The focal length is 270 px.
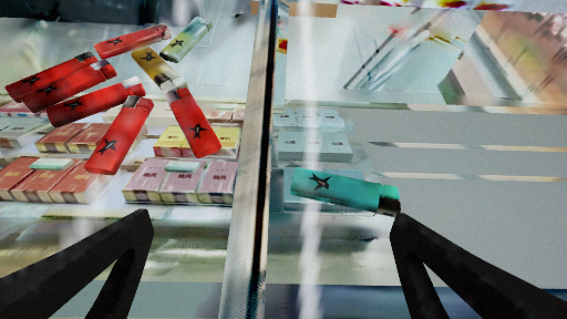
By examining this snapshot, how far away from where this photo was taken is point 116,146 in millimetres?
212

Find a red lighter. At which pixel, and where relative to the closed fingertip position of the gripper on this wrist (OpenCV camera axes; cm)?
[72,85], offset (-19.5, -9.5, 14.1)

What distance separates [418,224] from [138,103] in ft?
0.793

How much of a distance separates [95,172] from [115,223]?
0.145m

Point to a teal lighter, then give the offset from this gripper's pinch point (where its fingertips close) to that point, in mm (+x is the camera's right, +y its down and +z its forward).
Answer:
[323, 182], offset (34, -9, 90)

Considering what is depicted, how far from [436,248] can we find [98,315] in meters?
0.109

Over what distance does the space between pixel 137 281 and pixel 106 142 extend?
157 mm

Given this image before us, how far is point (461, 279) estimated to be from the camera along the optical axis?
0.236 ft

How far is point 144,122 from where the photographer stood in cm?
23.7

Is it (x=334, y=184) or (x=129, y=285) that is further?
(x=334, y=184)

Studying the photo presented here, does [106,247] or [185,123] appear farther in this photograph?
[185,123]

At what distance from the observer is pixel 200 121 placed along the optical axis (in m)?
0.230

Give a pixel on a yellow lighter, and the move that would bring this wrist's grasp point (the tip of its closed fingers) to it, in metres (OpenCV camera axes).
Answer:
(154, 61), offset (-0.129, -0.127, 0.165)

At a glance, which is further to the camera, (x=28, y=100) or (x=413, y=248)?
(x=28, y=100)

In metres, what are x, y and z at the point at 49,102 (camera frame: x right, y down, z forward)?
(-0.213, -0.052, 0.242)

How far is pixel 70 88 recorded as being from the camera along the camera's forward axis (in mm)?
249

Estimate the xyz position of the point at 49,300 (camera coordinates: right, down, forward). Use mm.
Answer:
(-54, 32, 61)

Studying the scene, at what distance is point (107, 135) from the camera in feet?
0.714

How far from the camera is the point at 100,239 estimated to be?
7.8 centimetres

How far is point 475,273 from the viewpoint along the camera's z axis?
6.7 cm
